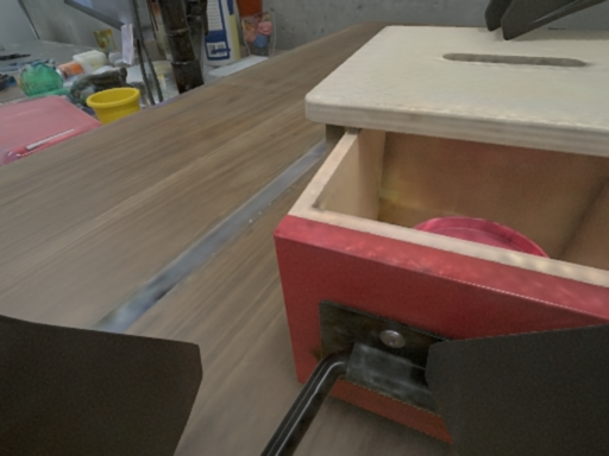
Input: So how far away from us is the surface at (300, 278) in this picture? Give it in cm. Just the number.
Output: 10.6
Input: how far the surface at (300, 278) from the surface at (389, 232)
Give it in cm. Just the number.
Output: 3.0
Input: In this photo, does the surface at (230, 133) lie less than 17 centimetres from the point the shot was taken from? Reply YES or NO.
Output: NO
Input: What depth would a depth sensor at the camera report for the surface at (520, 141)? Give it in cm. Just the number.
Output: 11.6
